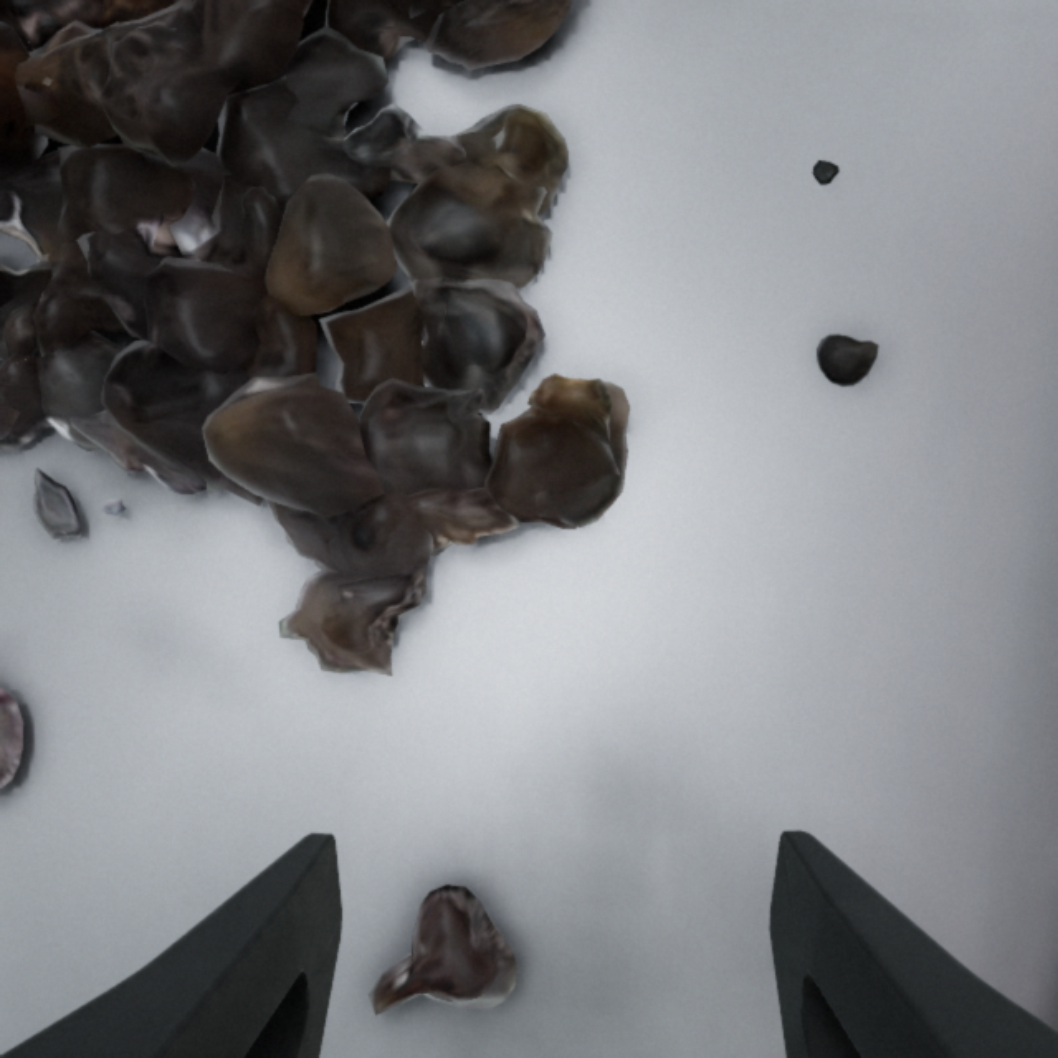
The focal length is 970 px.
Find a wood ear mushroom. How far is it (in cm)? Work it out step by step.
Pixel: (142, 286)
Edge pixels: (89, 233), (256, 348)
Span in pixels = √((256 - 89)² + (348 - 233)²) = 203 px
Physical span ≈ 4.9 cm
Depth = focal length × physical span / span in pixels = 970 × 4.9 / 203 = 23.4 cm
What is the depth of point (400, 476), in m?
0.236
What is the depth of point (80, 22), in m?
0.256
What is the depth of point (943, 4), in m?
0.265
